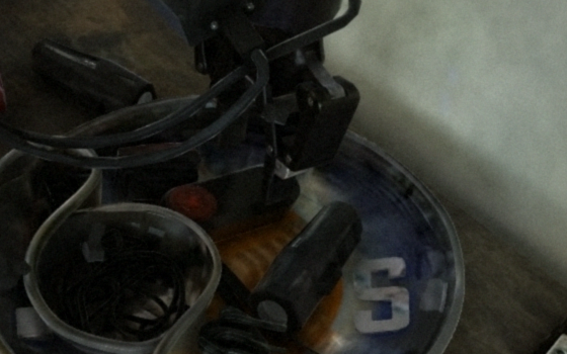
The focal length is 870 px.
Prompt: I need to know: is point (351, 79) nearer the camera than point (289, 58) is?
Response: No

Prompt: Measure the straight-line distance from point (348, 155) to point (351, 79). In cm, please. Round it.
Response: 11

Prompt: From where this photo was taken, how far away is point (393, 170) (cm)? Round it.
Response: 58

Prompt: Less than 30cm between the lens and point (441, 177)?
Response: No

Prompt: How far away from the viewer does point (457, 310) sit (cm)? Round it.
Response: 48

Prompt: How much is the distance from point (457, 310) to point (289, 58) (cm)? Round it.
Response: 17

